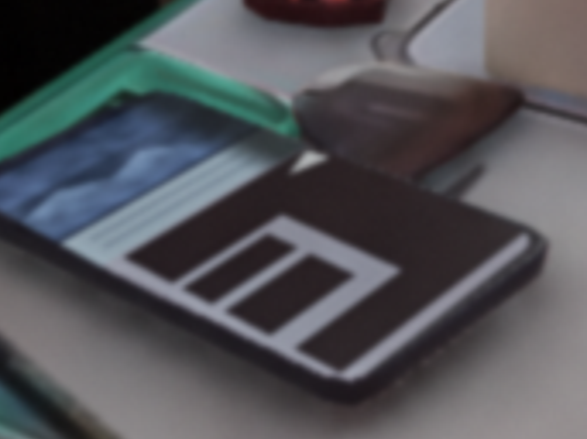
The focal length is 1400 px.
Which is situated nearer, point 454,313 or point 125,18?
point 454,313

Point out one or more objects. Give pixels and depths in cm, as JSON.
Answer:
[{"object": "mobile phone", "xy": [139, 173], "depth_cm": 41.0}]

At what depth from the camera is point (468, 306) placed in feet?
1.126

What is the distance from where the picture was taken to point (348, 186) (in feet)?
1.291

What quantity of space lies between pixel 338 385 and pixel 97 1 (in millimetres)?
678

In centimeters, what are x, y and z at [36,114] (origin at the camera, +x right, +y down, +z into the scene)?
(-8.3, -3.4, 46.4)

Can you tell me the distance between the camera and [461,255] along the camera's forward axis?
14.20 inches

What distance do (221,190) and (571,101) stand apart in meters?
0.131

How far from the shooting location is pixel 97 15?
96.7 cm

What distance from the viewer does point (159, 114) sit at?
43.8 cm

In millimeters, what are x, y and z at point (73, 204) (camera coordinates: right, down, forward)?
(-61, -4, 400)

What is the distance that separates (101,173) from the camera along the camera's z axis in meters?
0.412

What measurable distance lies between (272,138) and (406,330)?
0.337 feet

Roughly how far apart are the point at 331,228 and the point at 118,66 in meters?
0.141

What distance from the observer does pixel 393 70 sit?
472 millimetres

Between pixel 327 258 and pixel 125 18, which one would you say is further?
pixel 125 18

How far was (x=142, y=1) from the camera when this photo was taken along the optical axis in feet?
3.293

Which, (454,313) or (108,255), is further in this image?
(108,255)
